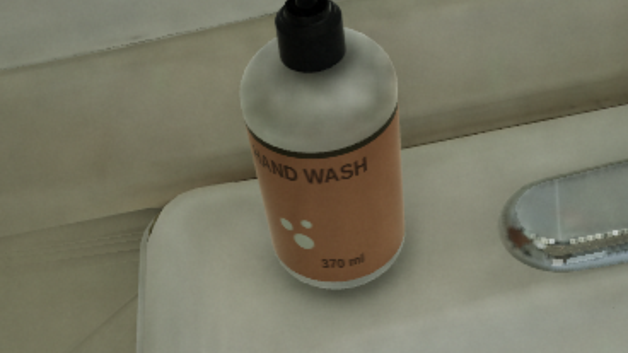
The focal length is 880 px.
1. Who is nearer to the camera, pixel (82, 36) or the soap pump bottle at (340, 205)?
The soap pump bottle at (340, 205)
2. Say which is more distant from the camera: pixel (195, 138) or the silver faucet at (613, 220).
Pixel (195, 138)
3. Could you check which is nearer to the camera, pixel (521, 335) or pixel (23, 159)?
Pixel (521, 335)
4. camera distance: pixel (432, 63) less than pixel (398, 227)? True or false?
False
